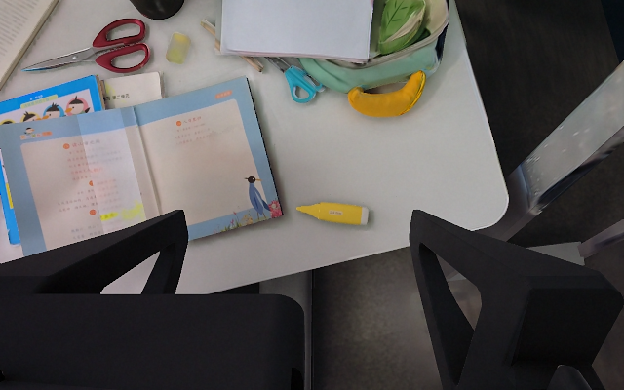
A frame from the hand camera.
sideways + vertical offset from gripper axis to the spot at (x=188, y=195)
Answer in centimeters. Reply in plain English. Aligning the claw with the spot at (x=188, y=195) in the gripper frame takes 17.0 centimeters left and 19.1 centimeters down.
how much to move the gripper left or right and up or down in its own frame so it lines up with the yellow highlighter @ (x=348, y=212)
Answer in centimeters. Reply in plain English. To center the yellow highlighter @ (x=348, y=212) on the tool axis, the gripper moves 5.7 centimeters right and 20.8 centimeters down.
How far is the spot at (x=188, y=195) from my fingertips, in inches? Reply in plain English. The spot at (x=188, y=195) sits 17.2 inches from the gripper's fingertips.
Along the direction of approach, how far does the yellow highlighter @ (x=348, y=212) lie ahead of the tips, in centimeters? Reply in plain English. The approach-axis offset between the TCP and the yellow highlighter @ (x=348, y=212) is 33.5 centimeters.
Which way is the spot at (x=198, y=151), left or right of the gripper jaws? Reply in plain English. Measured against the claw, the spot at (x=198, y=151) lies left.
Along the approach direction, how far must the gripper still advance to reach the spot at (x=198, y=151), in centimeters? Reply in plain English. Projected onto the approach axis, the distance from the fingertips to the spot at (x=198, y=151) comes to 38.8 centimeters.
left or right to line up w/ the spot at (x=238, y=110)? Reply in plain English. In the photo, the spot at (x=238, y=110) is found to the left of the gripper.
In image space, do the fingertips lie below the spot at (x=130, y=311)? No.
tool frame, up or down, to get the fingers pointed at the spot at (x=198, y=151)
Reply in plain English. In the end effector's frame, pointing straight at the spot at (x=198, y=151) requires the gripper to move down.
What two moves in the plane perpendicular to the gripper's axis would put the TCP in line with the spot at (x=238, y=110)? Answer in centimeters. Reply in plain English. The in-plane displacement from the gripper axis to the spot at (x=238, y=110) amounts to 10.0 centimeters left and 8.8 centimeters down.
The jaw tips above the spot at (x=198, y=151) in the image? No.
